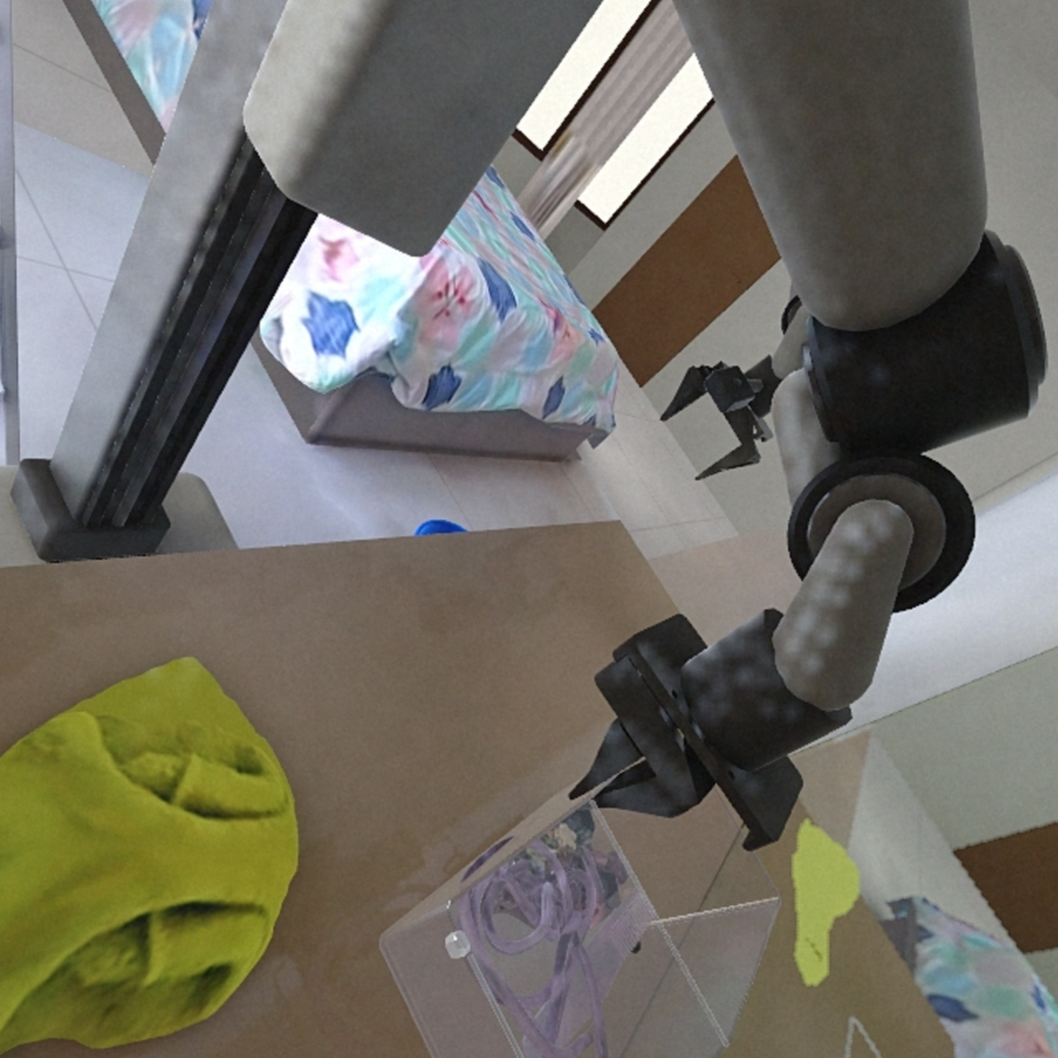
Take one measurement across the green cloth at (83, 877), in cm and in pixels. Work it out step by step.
Real span: about 12.8 cm
Edge pixels: (39, 727), (132, 1042)
Span in the image = sqrt((132 - 39)^2 + (1042 - 727)^2) = 328 px
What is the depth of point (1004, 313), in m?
0.168
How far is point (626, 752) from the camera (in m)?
0.260
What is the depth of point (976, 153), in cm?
15.3
